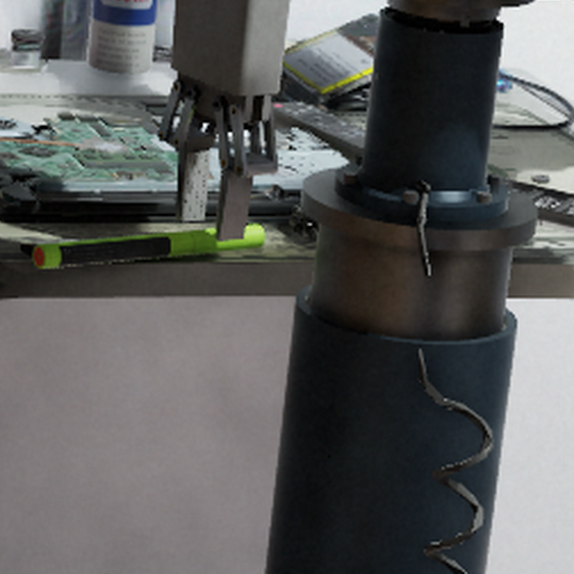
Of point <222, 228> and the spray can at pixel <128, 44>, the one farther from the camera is the spray can at pixel <128, 44>.
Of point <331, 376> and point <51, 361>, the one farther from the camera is point <51, 361>.
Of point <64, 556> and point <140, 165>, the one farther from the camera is point <64, 556>.
